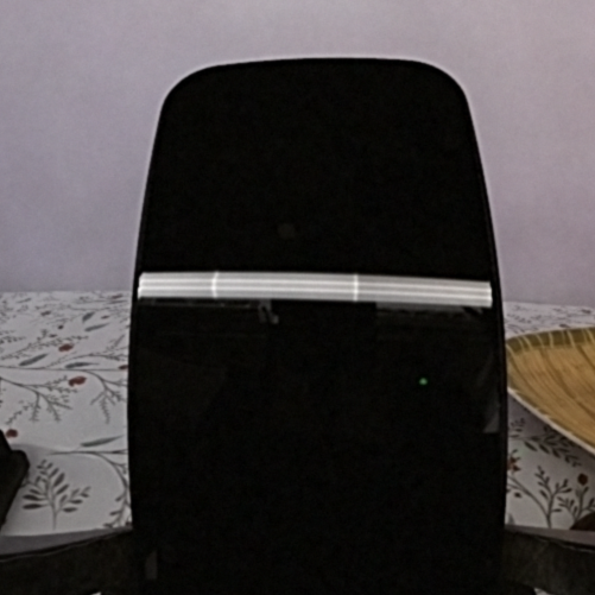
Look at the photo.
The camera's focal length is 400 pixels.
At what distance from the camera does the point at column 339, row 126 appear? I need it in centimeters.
8.0 cm.
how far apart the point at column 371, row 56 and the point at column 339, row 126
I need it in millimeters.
398 mm.
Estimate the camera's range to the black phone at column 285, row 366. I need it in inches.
2.7 in.
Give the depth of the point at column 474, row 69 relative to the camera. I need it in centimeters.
38.4 cm.
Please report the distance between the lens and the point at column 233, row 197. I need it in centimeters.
7.8 cm.
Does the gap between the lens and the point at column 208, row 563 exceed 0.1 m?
No.
